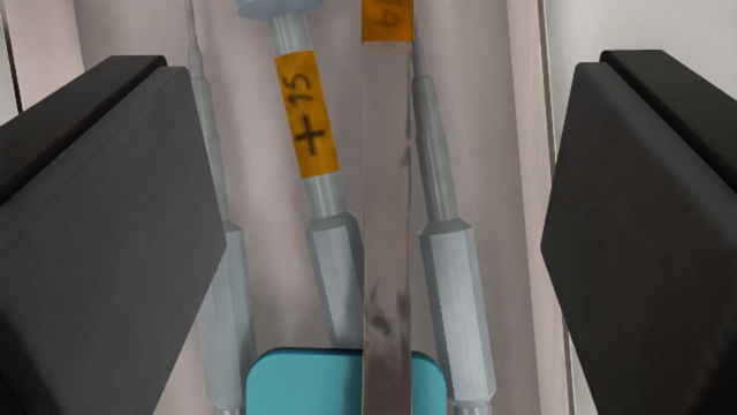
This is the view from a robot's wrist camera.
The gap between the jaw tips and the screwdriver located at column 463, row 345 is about 5 centimeters.
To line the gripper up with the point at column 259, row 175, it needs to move 3 centimeters left.
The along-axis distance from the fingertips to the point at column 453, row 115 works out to 5 centimeters.
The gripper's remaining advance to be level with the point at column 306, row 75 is 4 centimeters.
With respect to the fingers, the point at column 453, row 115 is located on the right.
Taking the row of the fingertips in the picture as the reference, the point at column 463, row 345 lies below it.
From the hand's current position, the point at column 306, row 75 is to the left.
